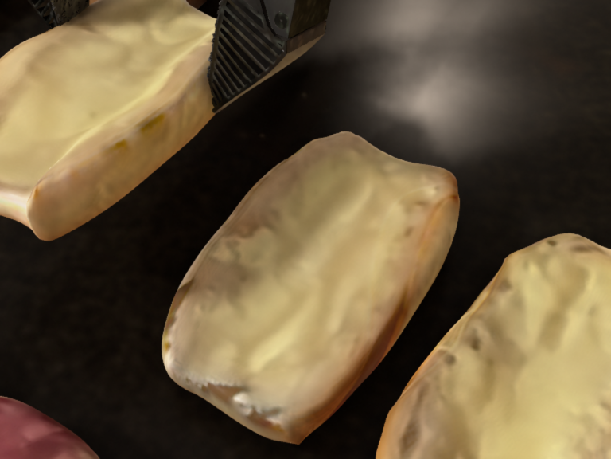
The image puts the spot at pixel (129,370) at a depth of 328 millimeters.
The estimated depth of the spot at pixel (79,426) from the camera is 315 millimeters.
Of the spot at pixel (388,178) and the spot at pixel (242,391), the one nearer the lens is the spot at pixel (242,391).
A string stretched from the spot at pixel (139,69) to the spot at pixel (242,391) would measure 119 millimeters.
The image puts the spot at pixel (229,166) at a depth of 386 millimeters.
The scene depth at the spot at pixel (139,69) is 331 millimeters.
